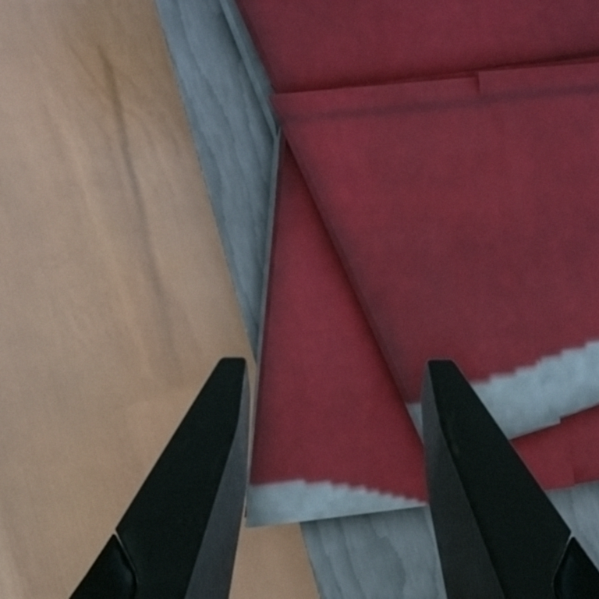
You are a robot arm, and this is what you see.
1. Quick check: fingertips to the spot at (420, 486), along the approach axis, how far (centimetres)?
0.8 cm.
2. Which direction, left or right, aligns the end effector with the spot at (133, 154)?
Left.
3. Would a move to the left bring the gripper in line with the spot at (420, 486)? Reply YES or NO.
NO.
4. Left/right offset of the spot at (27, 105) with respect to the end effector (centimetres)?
Left: 9.8 cm.
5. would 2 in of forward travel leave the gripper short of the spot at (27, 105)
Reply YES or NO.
YES.
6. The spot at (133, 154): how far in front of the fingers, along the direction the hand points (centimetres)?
13.0 cm.
